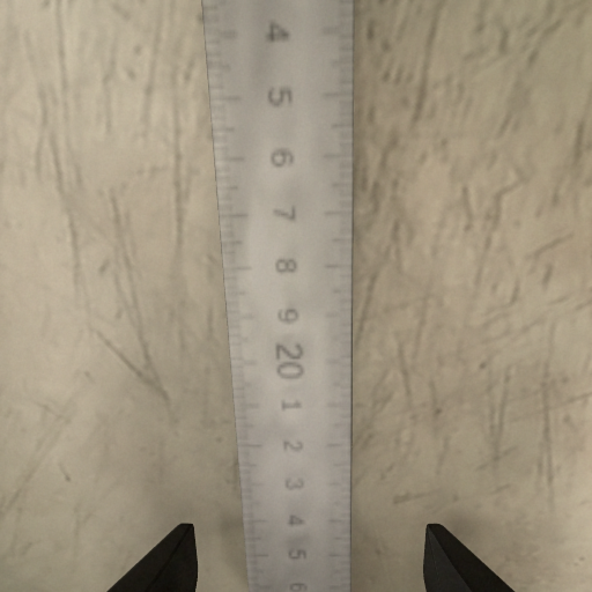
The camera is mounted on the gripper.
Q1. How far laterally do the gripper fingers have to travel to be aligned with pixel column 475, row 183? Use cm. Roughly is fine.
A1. 3 centimeters right

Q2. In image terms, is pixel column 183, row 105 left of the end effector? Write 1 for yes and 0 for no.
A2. 1

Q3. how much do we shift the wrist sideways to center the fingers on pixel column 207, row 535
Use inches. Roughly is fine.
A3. 1 inch left

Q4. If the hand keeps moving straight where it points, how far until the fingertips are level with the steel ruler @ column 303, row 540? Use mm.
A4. 7 millimeters

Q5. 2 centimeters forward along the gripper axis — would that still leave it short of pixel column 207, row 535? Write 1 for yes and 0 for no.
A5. 0

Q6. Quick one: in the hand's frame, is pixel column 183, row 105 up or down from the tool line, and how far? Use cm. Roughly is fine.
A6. 9 centimeters up

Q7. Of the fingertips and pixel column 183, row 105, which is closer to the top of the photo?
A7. pixel column 183, row 105

